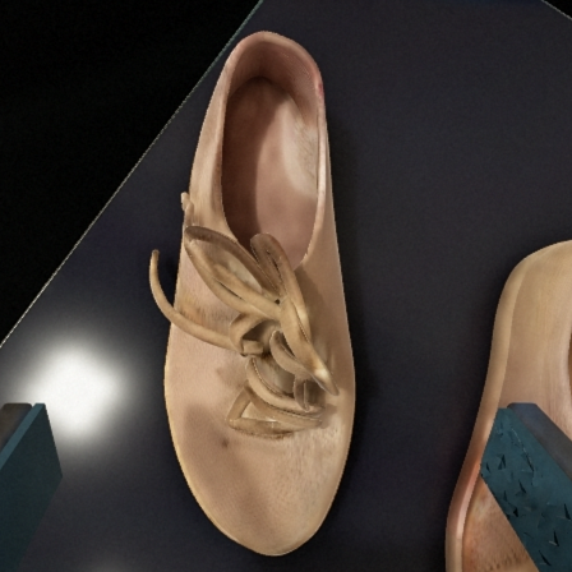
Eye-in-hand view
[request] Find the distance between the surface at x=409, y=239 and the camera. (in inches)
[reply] 8.3 inches
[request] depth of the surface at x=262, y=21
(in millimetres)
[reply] 230 millimetres
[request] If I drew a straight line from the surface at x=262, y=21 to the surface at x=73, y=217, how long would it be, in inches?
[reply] 4.6 inches
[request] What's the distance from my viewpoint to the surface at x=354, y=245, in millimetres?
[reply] 209 millimetres
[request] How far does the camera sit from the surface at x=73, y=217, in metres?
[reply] 0.207 metres
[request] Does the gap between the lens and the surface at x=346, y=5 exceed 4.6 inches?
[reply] yep
